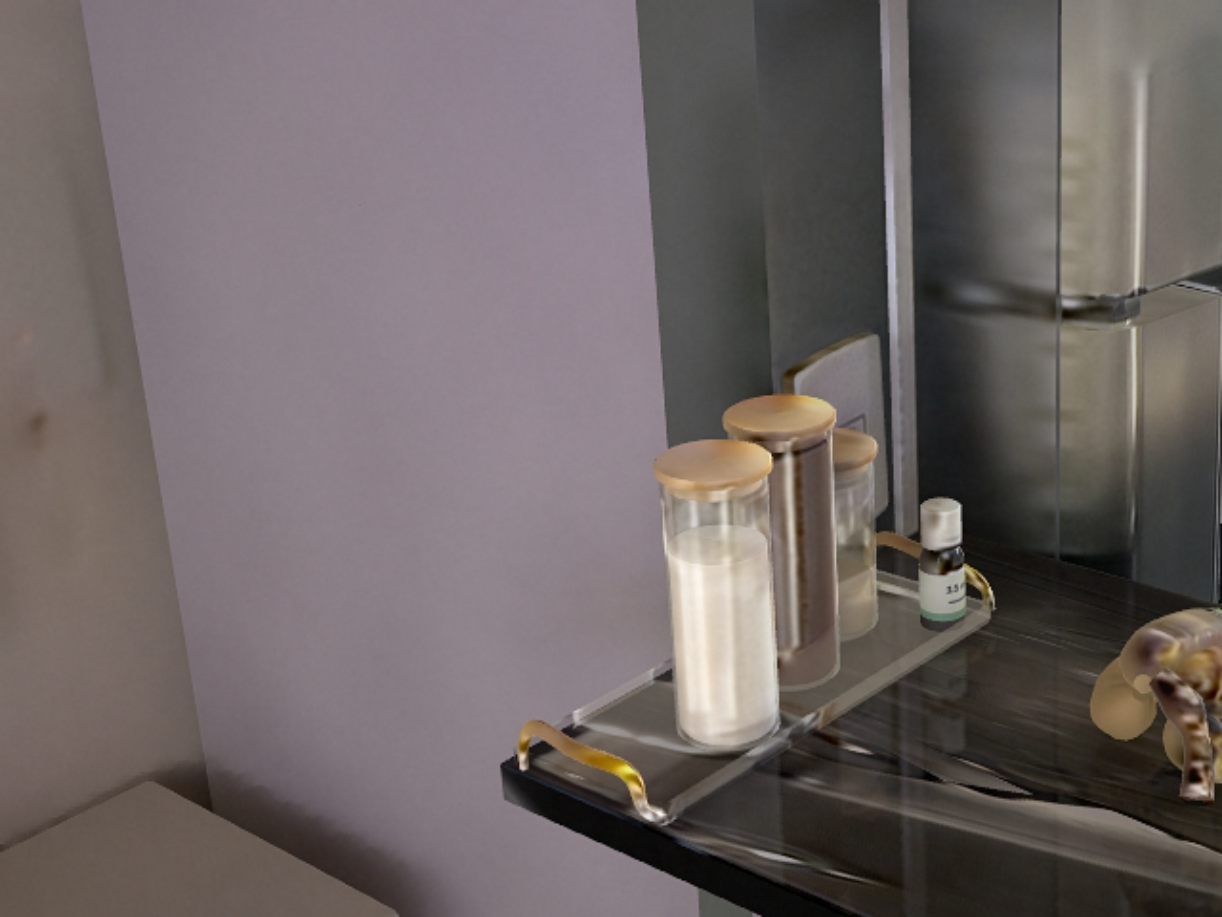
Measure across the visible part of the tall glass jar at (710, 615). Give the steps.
Physical size ≈ 5.6 cm
Edge pixels: (668, 617), (774, 612)
Apparent size = √((774 − 668)² + (617 − 612)²) = 106 px
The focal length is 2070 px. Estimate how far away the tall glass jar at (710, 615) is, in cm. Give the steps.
Distance = focal length × physical size ÷ apparent size = 2070 × 5.6 ÷ 106 = 109.4 cm
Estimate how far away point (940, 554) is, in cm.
119.0
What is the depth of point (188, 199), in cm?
158.5
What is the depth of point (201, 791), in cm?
185.1
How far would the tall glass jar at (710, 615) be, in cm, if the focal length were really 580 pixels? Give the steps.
Distance = focal length × physical size ÷ apparent size = 580 × 5.6 ÷ 106 = 30.6 cm
